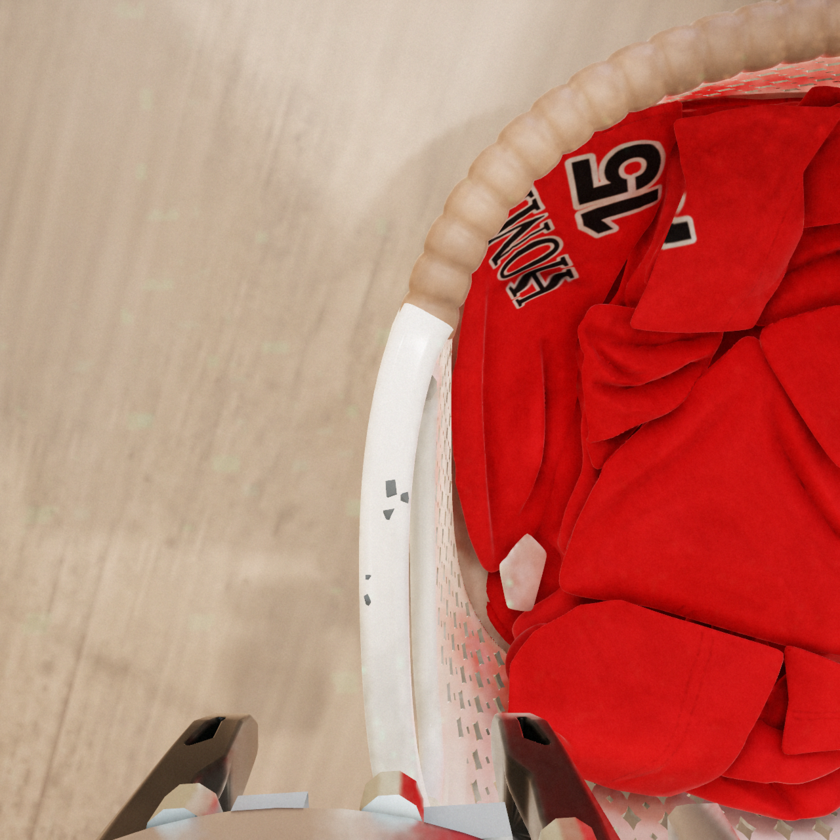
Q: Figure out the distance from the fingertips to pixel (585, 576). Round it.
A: 5 in
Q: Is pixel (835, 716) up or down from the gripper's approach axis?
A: down
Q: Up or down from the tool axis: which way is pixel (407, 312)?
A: up
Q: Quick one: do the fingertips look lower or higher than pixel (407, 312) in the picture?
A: lower
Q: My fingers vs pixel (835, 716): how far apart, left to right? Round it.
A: 5 in right
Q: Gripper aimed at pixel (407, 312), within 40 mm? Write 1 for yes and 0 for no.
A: 0
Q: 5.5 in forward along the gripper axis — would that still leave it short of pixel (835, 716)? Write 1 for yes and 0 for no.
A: 0
